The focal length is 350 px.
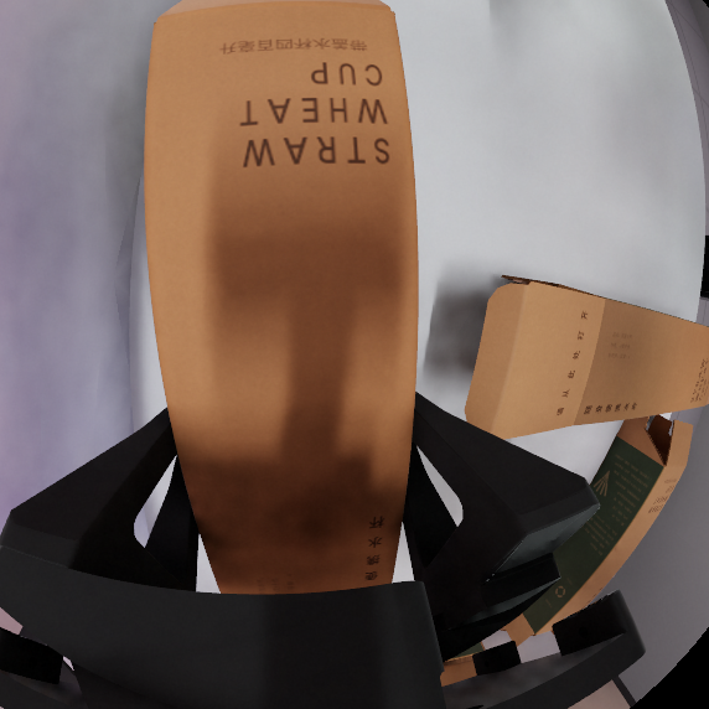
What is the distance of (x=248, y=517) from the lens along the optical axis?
3.57 inches

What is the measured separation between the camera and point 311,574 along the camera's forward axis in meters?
0.10

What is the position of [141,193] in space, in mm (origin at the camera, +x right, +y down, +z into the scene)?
(-105, -79, 138)

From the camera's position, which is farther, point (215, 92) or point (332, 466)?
point (332, 466)

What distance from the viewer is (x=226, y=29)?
2.06 inches

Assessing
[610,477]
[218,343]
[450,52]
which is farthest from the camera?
[610,477]

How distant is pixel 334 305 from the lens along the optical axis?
7.7 cm

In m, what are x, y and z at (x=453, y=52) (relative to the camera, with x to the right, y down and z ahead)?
(0.065, -0.171, 0.144)

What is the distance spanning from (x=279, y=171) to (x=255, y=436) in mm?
63

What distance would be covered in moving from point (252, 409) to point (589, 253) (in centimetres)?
23.4

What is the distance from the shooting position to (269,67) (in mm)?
58

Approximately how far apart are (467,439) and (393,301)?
0.04m

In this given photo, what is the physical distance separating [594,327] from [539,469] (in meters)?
0.11

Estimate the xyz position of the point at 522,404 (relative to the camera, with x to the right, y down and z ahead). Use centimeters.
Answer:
(6.7, 2.1, 12.9)

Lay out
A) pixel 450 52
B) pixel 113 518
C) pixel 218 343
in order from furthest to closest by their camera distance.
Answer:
pixel 450 52, pixel 218 343, pixel 113 518

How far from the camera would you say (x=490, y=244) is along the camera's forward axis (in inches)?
7.11

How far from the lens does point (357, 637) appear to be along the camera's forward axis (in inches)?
1.33

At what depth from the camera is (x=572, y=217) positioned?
0.19m

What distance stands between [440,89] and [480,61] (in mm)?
41

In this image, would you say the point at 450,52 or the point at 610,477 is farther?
the point at 610,477

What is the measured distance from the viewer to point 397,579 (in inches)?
9.81
